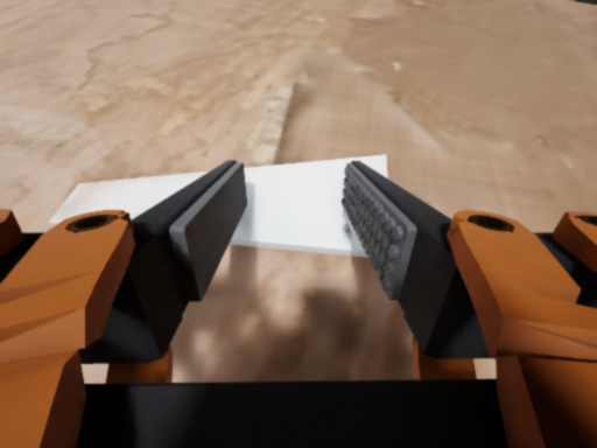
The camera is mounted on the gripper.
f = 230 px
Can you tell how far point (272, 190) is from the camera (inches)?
4.7 in
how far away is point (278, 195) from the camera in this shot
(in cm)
11.7 cm
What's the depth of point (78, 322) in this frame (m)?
0.020 m
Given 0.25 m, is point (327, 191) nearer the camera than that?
yep
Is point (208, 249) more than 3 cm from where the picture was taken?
yep
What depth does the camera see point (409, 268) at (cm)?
5.1 cm
